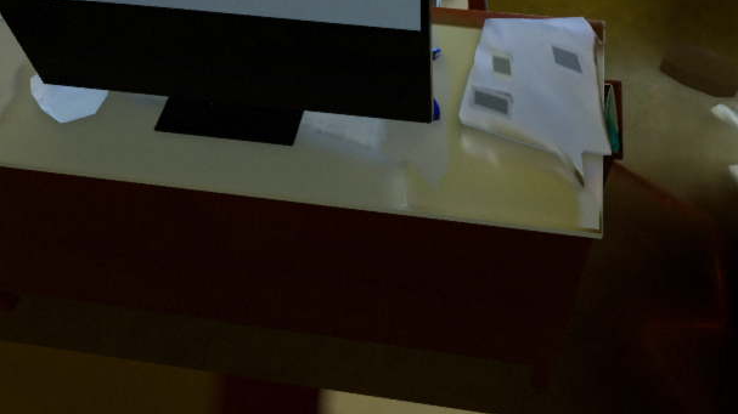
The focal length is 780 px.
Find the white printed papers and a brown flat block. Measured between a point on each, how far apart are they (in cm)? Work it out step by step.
White printed papers: pixel (550, 112), depth ~ 144.7 cm
Brown flat block: pixel (702, 75), depth ~ 244.9 cm
Gap in the image plane ~ 67.4 cm
Depth gap = 244.9 - 144.7 = 100.2 cm
Distance = sqrt(gap in the image plane**2 + depth gap**2) = sqrt(67.4**2 + 100.2**2) = 120.8 cm
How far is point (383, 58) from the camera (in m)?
1.26
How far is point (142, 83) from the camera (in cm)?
141.6
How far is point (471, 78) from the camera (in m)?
1.50
